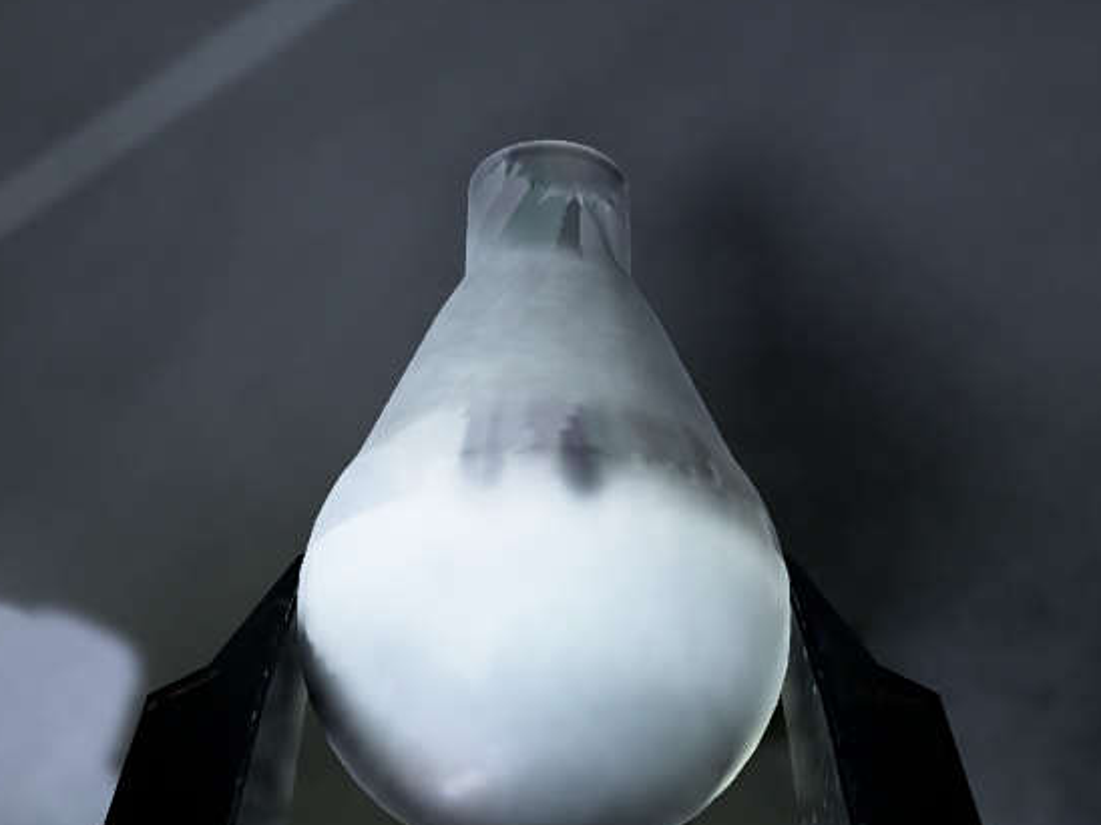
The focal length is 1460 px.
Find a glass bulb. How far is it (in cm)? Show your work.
Location: (491, 553)
Endpoints: (371, 431), (789, 620)
Apparent span = sqrt((789 - 371)**2 + (620 - 431)**2) = 459 px
Actual span ~ 5.0 cm
Distance = focal length * actual span / apparent span = 1460 * 5.0 / 459 = 15.9 cm
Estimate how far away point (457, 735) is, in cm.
14.6
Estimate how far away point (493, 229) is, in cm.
18.8
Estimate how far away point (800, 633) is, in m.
0.158
